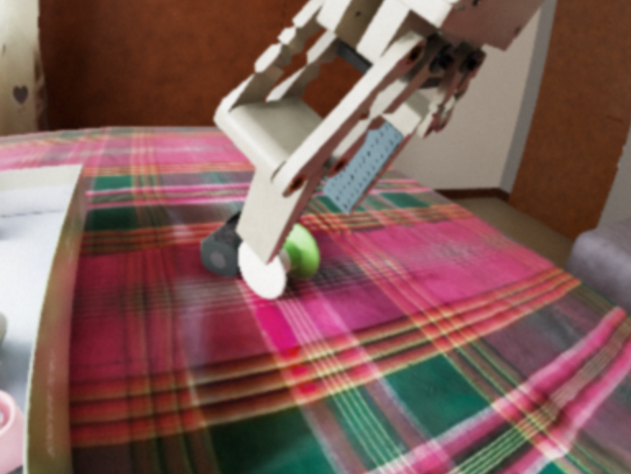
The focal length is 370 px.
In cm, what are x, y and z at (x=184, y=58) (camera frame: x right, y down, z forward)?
(-46.3, -60.3, 110.3)

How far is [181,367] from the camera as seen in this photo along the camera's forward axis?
0.14 meters

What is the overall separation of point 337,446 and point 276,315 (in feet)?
0.26

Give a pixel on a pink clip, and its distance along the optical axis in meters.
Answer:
(9, 446), 0.076 meters

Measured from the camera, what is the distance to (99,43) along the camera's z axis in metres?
0.95

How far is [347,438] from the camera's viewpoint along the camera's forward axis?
0.12 m

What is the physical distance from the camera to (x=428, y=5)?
64mm

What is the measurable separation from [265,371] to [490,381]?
0.11 m

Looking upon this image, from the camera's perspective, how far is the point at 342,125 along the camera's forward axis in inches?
3.28

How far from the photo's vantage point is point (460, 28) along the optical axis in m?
0.07

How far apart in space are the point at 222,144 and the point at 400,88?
1.351 ft

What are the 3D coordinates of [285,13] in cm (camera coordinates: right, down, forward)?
(-12.7, -81.0, 116.3)

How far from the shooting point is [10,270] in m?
0.17

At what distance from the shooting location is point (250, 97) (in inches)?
3.74

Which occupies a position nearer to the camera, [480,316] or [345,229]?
[480,316]

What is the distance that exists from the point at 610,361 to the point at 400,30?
0.22 metres

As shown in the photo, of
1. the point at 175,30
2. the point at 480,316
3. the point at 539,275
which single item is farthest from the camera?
the point at 175,30

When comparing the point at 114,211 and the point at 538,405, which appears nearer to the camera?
the point at 538,405
